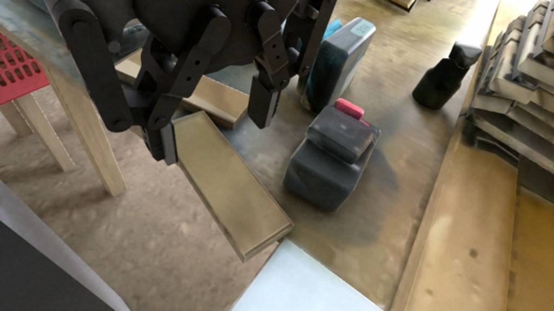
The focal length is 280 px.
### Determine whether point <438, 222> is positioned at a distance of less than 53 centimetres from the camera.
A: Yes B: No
A

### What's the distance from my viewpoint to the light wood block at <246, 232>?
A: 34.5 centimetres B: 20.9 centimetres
B

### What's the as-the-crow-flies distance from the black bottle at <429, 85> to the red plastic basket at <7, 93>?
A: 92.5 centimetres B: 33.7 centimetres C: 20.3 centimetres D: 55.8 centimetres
A

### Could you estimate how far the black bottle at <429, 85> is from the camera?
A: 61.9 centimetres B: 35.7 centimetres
B

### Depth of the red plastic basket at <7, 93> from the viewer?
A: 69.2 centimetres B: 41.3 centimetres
A

